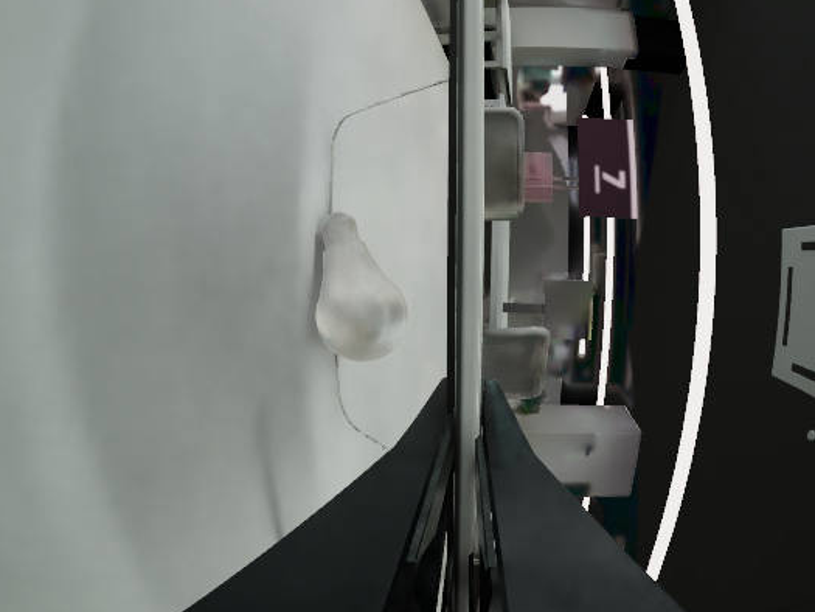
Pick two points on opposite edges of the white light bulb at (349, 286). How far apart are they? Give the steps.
True size ≈ 5.4 cm
Opposite edges: (321, 284), (400, 290)
Size in pixels = √((400 − 321)² + (290 − 284)²) = 79 px
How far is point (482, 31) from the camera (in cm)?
6.1
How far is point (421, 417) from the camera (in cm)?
7.6
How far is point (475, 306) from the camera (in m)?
0.065
